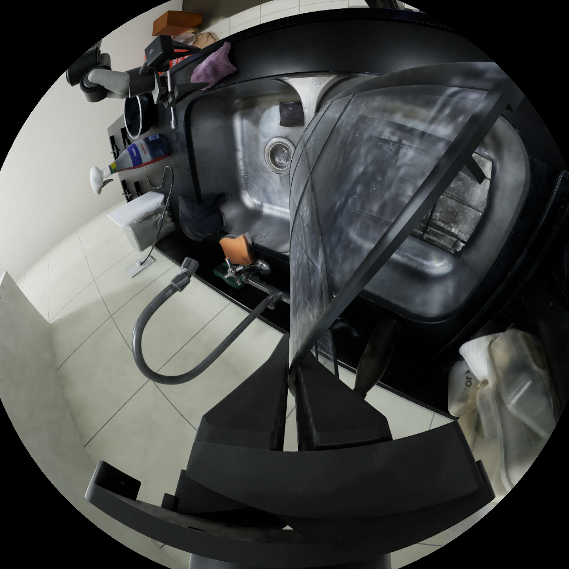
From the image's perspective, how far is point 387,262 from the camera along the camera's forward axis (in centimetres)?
48.6

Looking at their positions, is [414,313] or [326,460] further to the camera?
[414,313]

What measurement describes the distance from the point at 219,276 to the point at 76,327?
58.6 centimetres

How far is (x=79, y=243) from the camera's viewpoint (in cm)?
89.2

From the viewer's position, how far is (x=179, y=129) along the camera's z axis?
0.409 metres

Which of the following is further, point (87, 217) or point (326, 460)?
point (87, 217)

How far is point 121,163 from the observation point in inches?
14.98

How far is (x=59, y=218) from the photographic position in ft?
2.939

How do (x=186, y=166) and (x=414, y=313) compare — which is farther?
(x=186, y=166)

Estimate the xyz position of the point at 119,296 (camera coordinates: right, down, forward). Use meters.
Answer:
(-0.583, 0.042, 0.585)

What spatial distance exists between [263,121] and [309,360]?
0.637m

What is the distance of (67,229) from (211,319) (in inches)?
66.03

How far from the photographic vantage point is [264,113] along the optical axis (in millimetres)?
453

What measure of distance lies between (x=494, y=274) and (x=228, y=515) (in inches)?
15.72

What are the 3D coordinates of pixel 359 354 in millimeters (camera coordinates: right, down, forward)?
(169, 158, 436)

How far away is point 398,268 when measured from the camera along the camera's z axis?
1.544 feet

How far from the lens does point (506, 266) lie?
190 millimetres
